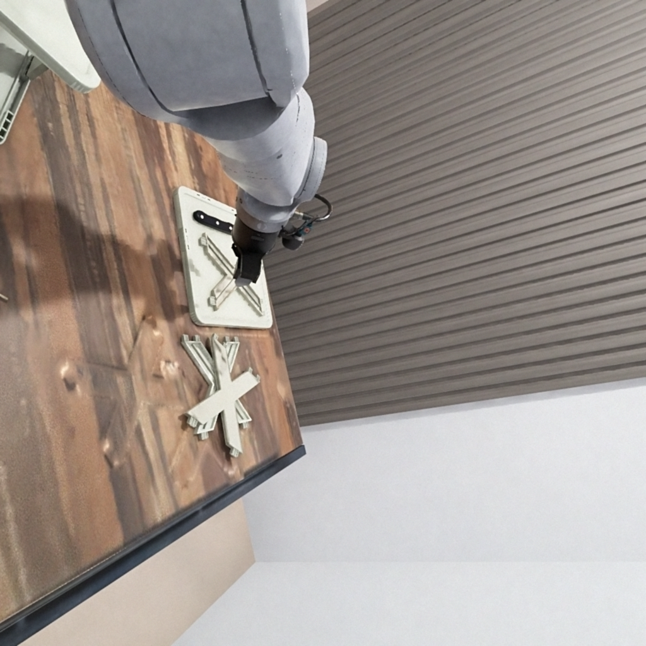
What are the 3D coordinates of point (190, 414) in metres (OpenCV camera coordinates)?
(-0.205, 0.142, 0.692)

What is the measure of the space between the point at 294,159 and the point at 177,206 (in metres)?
0.45

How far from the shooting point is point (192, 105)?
256mm

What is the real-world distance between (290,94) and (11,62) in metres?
0.53

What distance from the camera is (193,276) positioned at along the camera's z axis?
779 millimetres

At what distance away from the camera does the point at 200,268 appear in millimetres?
803

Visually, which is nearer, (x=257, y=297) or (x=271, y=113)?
(x=271, y=113)

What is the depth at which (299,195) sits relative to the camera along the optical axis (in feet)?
1.83

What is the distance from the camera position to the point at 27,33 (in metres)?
0.40

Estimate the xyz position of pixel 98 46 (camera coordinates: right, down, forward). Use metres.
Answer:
(-0.108, -0.132, 0.215)

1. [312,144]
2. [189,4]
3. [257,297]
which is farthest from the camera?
[257,297]

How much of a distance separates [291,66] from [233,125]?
3.40 inches

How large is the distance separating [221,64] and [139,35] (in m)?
0.04

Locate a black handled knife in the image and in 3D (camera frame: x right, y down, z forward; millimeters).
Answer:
[212,224], at (-207, -185, 845)

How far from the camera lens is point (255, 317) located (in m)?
0.93

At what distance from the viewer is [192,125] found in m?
0.30

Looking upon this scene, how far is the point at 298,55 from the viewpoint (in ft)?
0.76

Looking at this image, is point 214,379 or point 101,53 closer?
point 101,53
